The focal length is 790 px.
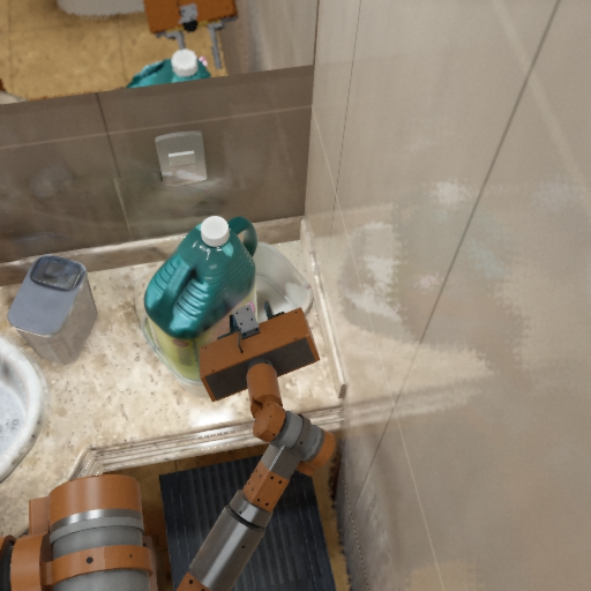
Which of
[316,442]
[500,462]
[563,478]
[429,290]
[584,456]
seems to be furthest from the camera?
[316,442]

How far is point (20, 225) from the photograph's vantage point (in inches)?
52.07

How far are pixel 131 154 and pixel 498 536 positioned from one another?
81.8 centimetres

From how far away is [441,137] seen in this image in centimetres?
64.3

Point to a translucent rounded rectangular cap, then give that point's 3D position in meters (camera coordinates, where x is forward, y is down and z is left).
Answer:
(65, 274), at (1.277, -0.035, 0.374)

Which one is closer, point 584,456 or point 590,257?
point 590,257

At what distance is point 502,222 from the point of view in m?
0.546

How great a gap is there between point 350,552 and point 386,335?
0.786 m

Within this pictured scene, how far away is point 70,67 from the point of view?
103.8cm

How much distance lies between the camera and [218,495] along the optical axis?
1702 millimetres

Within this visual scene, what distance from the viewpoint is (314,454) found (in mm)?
936

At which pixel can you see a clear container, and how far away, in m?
[64, 343], 1.301 m

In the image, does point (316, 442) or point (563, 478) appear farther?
point (316, 442)

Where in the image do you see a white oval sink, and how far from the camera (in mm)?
[14, 368], 1362 mm

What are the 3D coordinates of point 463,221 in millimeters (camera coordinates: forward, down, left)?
(624, -59, -133)

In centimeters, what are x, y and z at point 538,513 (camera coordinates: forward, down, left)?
(56.7, 15.7, -17.5)

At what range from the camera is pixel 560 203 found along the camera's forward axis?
458 mm

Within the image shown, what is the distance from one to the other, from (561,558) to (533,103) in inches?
12.03

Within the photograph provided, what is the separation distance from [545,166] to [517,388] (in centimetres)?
17.5

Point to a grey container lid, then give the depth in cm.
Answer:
(35,305), 127.3 cm

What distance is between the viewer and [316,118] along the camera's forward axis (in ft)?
3.877
